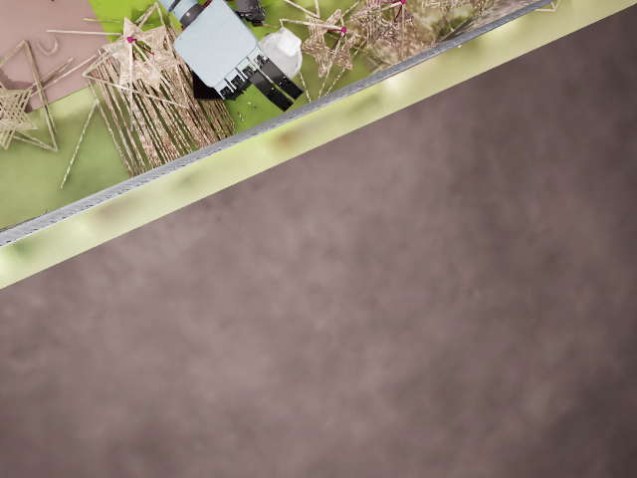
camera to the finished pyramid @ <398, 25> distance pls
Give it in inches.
Roughly 37.3 in.

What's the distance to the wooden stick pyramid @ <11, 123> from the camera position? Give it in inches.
Roughly 32.9 in.

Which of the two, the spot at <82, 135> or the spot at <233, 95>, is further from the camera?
The spot at <82, 135>.

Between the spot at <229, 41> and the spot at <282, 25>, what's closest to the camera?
The spot at <229, 41>.

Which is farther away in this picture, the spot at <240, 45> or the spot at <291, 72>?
The spot at <291, 72>.

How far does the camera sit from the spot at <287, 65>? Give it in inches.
Roughly 32.9 in.

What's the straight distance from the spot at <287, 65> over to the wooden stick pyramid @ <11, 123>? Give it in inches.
Roughly 19.8 in.

